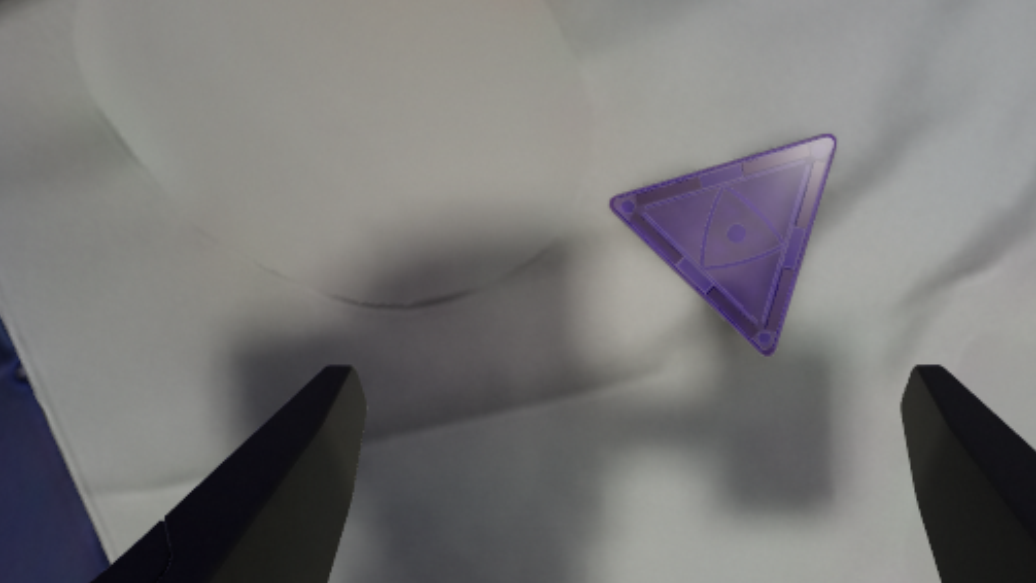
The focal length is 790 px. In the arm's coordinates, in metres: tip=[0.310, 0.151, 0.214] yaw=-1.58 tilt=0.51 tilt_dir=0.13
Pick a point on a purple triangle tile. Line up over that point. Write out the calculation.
Purple triangle tile: pixel (765, 196)
Where the gripper would land: (661, 256)
Error right in the picture: about 0.033 m
Error up in the picture: about 0.020 m
Picture right, in the arm's axes = (cos(yaw), sin(yaw)) = (cos(-1.58), sin(-1.58)) = (-0.009, -1.000)
Picture up, in the arm's axes = (-sin(yaw), cos(yaw)) = (1.000, -0.009)
Move = error right * picture right + error up * picture up = 0.033 * (-0.009, -1.000) + 0.020 * (1.000, -0.009) = (0.020, -0.033) m
Target = tip + move = (0.310, 0.151) + (0.020, -0.033) = (0.330, 0.118) m
Length of the move = sqrt(0.020^2 + (-0.033)^2) = 0.039 m
Already lined up (within 0.02 m)? 0.039 >= 0.02, so no
